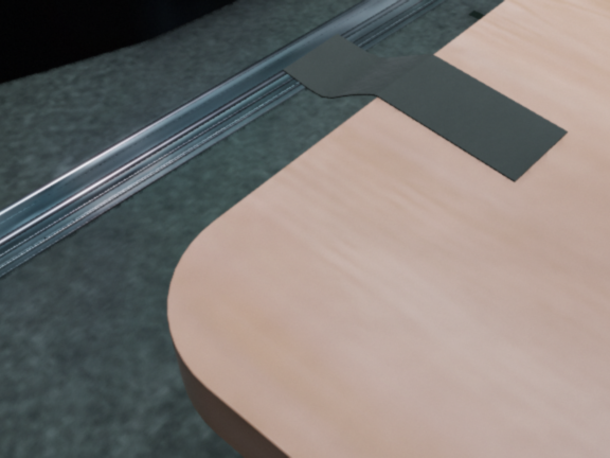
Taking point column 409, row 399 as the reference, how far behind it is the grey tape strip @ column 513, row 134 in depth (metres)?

0.040

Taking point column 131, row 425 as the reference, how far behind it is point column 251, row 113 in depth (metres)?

0.299

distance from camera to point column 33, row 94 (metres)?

1.223

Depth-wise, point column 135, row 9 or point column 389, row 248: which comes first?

point column 389, row 248

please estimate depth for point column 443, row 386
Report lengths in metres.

0.131

